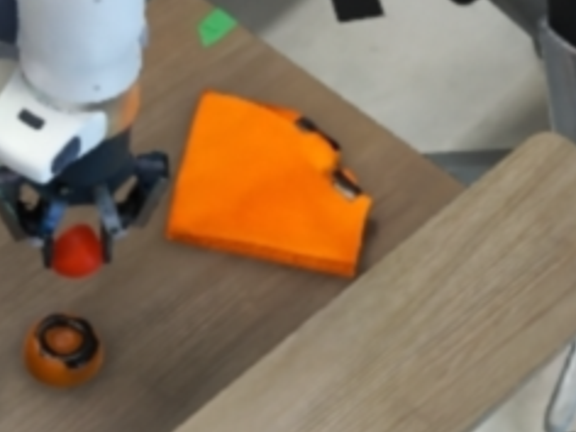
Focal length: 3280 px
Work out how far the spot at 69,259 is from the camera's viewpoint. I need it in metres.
The picture puts the spot at 69,259 at a depth of 2.55 m.

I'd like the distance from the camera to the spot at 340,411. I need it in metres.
Measured from the camera, the spot at 340,411 is 2.42 m away.

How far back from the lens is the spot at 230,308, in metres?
Relative to the camera, the spot at 230,308 sits at a depth of 2.64 m.

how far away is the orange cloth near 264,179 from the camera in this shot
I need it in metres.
The orange cloth near 264,179 is at a depth of 2.71 m.

